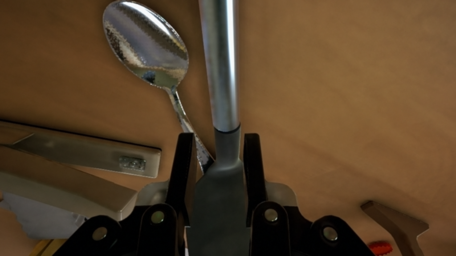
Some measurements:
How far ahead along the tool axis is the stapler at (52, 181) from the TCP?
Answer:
Approximately 0.7 inches.
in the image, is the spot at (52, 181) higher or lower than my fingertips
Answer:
In the image, the spot at (52, 181) appears lower than the fingertips.
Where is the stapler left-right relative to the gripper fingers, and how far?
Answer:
Roughly 4.6 inches to the left for the stapler.
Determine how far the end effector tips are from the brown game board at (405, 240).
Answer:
My estimate: 10.0 inches.
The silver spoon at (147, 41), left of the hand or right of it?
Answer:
Left!
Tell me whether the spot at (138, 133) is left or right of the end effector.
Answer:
Should be left.
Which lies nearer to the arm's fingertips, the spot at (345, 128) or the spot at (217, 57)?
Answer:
Closer one's the spot at (217, 57).
